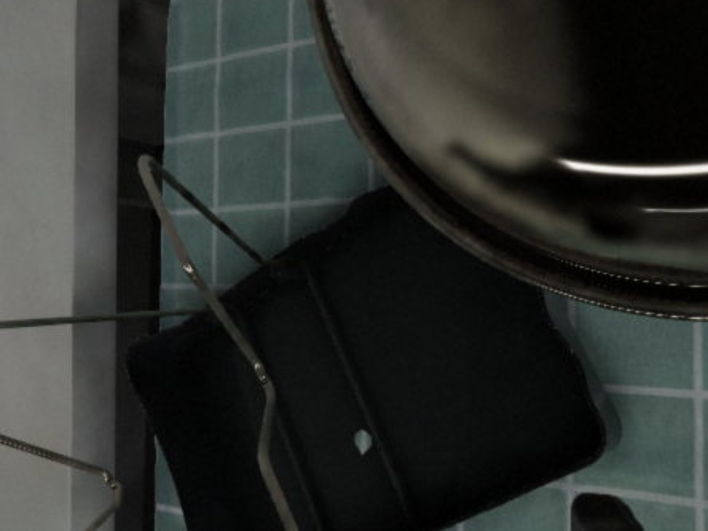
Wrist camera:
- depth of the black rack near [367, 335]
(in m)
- 0.365 metres.
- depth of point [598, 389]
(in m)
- 0.297 metres.
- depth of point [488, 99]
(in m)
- 0.167 metres.
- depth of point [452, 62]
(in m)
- 0.171 metres.
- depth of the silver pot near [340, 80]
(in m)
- 0.226 metres.
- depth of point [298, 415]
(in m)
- 0.384 metres.
